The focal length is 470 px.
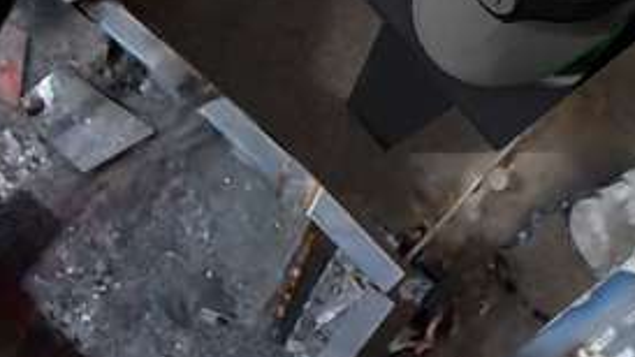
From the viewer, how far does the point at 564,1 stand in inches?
12.71

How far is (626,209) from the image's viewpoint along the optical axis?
106.2 cm

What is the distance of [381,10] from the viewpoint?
45.7cm

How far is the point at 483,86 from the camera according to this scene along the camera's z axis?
457 mm

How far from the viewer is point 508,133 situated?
455 mm

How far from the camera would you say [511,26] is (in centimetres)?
37.5

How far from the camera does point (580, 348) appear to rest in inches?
15.20
